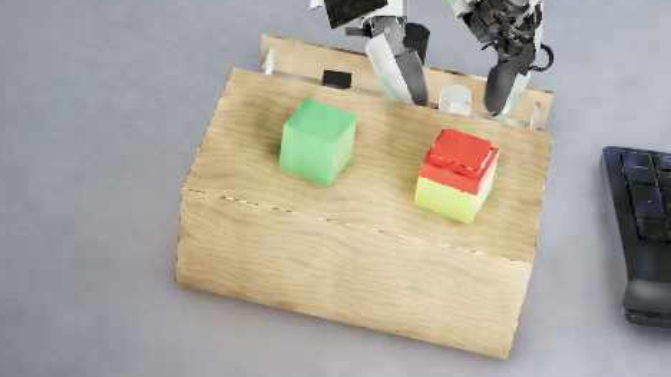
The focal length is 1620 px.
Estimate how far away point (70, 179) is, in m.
0.952
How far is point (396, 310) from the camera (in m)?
0.860
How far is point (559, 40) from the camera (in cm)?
109.6
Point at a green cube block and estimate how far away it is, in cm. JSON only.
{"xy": [326, 129], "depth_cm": 84.2}
